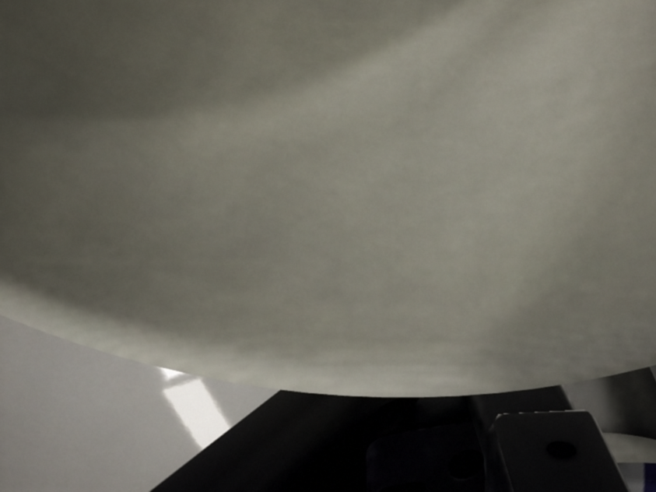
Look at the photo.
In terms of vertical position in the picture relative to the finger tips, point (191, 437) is further down.
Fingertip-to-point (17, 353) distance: 4.7 in.
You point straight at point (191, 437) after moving 3.2 in left and 1.8 in down.
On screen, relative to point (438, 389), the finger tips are higher.
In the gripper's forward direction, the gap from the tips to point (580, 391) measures 0.6 in.
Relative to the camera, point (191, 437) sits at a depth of 8.2 in.
